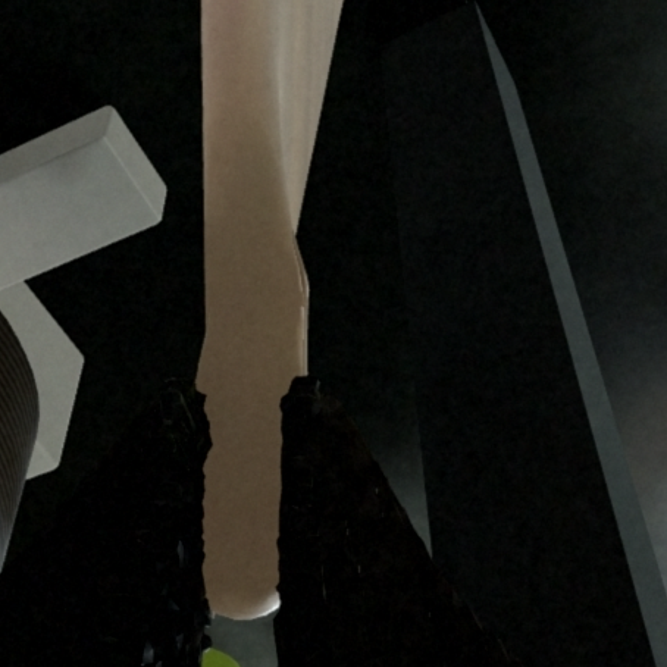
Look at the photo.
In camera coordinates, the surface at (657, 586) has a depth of 0.27 m.
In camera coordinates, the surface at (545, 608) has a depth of 0.24 m.
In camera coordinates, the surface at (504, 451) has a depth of 0.27 m.
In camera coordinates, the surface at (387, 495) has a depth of 0.08 m.
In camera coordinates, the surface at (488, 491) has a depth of 0.27 m.
